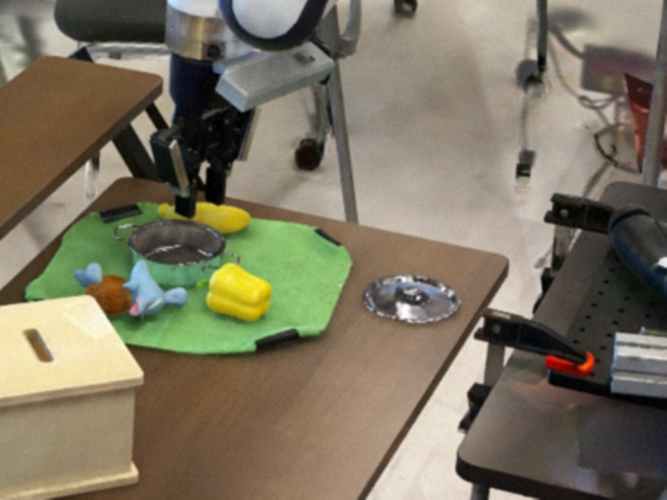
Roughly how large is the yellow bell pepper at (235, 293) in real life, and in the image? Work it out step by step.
Physical size ≈ 6.9 cm
Endpoints: (207, 278), (267, 311)
Size in the image = √((267 − 207)² + (311 − 278)²) = 68 px
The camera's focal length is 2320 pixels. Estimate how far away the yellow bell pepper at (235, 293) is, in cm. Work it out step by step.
Depth = focal length × physical size / size in the image = 2320 × 6.9 / 68 = 235.4 cm
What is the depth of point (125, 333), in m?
2.25
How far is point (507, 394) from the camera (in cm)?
203.4
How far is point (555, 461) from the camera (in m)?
1.94
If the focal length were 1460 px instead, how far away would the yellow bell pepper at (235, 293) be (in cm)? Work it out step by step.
Depth = focal length × physical size / size in the image = 1460 × 6.9 / 68 = 148.1 cm
